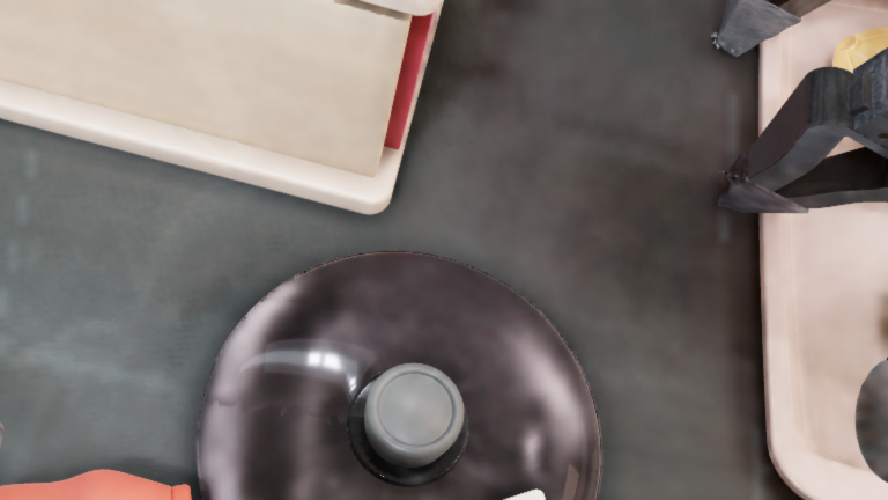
wrist-cam gripper alignment to the surface at column 38, row 396 (metres; use signs: + is right and up): -0.110, -0.135
jaw tip to the surface at column 830, row 342 distance (metres): 0.284
fingertip-to-surface at column 650, row 223 distance (metres): 0.275
fingertips to the surface at column 38, row 396 along approach axis (metres): 0.161
